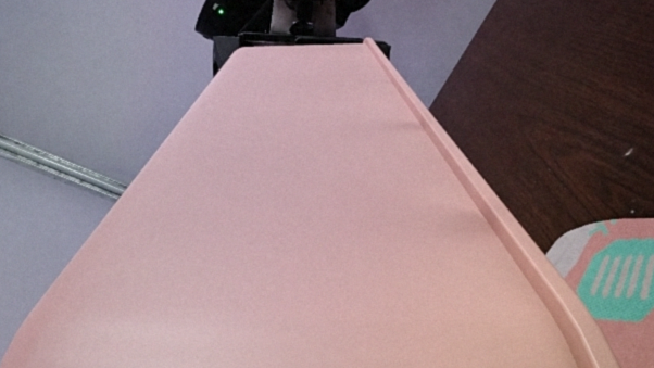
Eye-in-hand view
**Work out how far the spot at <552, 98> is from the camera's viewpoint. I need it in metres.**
Approx. 0.479 m.

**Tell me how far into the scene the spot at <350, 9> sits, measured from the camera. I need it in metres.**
Approx. 0.432 m.

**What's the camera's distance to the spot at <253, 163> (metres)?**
Approx. 0.125 m.

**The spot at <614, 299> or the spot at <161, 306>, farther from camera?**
The spot at <614, 299>.

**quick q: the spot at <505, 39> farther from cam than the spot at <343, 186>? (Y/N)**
Y.

